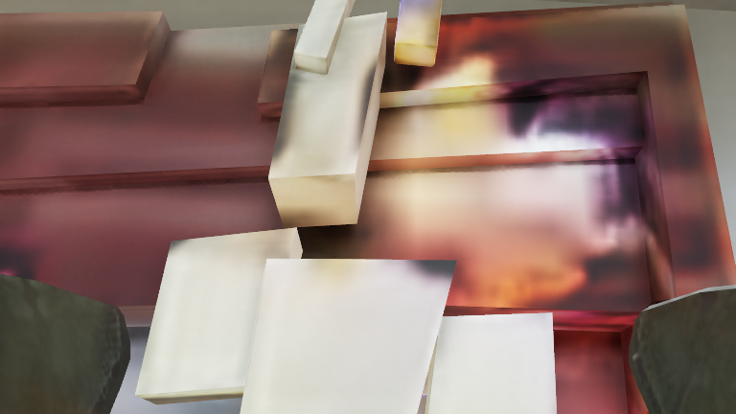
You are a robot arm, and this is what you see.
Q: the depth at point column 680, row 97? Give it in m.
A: Approximately 0.156 m.
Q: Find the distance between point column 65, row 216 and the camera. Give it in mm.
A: I'd say 160 mm.
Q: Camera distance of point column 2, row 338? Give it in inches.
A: Approximately 3.0 in.
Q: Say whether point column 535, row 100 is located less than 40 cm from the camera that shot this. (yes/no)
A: yes
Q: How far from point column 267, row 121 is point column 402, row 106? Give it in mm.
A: My estimate is 33 mm.
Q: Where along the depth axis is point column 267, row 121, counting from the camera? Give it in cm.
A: It's about 16.3 cm away.
